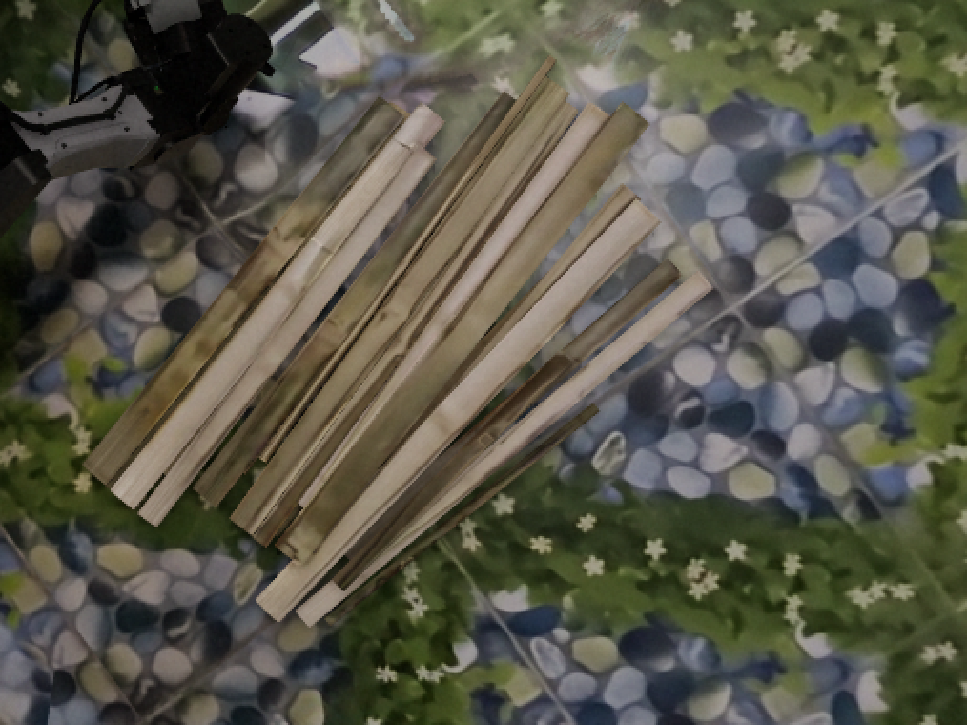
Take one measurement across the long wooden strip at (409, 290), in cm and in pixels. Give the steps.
Physical size ≈ 62.9 cm
Endpoints: (240, 527), (558, 84)
Apparent size = √((558 − 240)² + (527 − 84)²) = 545 px
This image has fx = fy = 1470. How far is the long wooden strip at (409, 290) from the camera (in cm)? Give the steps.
Distance from the camera = focal length × physical size ÷ apparent size = 1470 × 62.9 ÷ 545 = 169.7 cm
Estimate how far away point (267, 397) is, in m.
1.74
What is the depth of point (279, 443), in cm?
173.6
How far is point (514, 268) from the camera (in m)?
1.69
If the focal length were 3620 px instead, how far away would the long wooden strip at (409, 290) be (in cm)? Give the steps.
Distance from the camera = focal length × physical size ÷ apparent size = 3620 × 62.9 ÷ 545 = 417.8 cm
